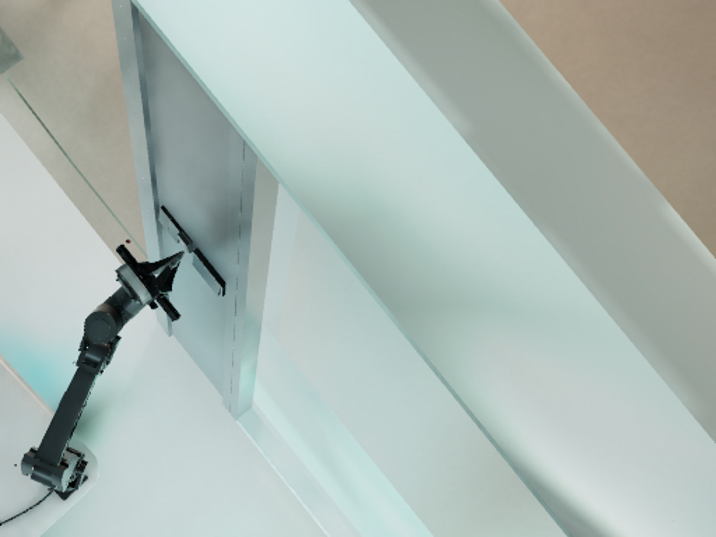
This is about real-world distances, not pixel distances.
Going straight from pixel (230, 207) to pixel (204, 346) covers 1.66 metres.
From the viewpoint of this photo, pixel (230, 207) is 3.22 metres away.
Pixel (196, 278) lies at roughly 4.20 metres from the camera.
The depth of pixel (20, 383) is 4.48 metres.
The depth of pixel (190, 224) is 3.77 metres.
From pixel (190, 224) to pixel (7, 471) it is 0.93 metres.
